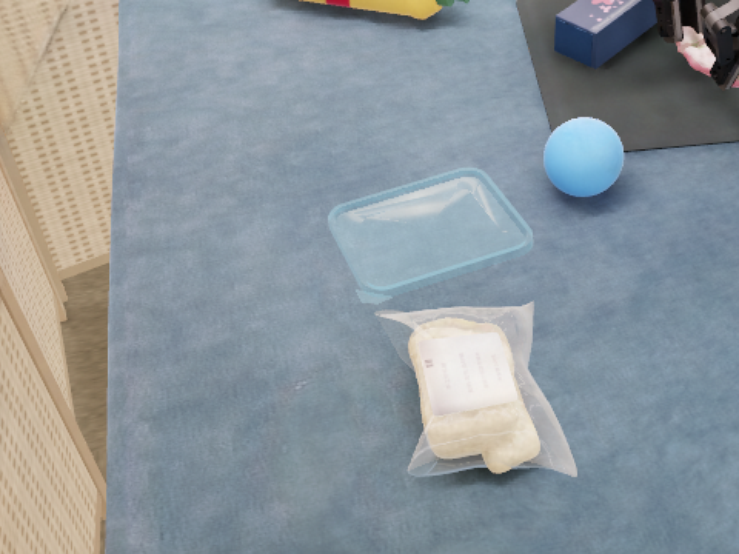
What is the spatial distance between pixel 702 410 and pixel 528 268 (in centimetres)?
17.2

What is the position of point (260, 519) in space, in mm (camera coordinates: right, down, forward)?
(-66, 147, 586)

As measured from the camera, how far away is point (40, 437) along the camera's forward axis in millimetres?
1222

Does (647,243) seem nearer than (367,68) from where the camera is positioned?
Yes

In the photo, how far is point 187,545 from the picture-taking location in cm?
57.7

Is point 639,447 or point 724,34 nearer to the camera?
point 639,447

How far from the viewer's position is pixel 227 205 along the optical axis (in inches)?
32.24

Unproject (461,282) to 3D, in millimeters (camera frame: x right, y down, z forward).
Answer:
(69, 4, 721)

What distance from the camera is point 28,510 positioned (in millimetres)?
1124

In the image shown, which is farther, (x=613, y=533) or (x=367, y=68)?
(x=367, y=68)

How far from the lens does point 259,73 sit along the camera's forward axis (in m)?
0.97

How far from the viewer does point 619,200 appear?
2.536 feet

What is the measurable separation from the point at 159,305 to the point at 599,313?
0.33 meters

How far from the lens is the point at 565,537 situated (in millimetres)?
556

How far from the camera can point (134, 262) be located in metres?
0.78

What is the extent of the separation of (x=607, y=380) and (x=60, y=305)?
138.9 cm

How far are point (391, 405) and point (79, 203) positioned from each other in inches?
49.95
